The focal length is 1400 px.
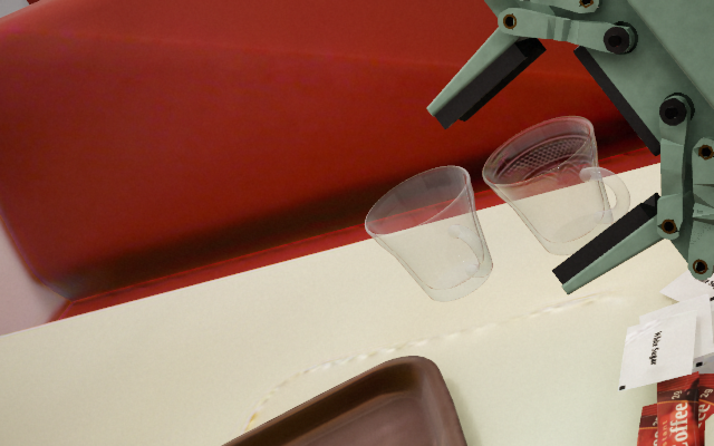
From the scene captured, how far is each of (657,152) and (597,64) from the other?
4.2 centimetres

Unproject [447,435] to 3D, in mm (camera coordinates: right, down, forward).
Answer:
(55, 129, 852)

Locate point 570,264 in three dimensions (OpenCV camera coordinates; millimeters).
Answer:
(88, 17, 575)

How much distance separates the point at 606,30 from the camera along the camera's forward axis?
0.536m

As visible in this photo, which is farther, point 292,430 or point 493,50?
point 292,430

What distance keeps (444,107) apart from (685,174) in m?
0.102

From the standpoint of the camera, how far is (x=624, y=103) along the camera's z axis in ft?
1.785

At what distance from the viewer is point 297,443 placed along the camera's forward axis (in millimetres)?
961

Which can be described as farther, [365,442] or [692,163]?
[365,442]

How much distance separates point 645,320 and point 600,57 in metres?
0.327

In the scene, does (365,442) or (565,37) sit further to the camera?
(365,442)

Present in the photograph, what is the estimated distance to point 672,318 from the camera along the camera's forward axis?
81.5cm

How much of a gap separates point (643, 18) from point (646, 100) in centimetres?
3.4

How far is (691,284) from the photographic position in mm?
888

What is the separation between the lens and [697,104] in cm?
52.9

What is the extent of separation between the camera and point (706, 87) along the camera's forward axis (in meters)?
0.517

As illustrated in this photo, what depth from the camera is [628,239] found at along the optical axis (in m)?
0.558
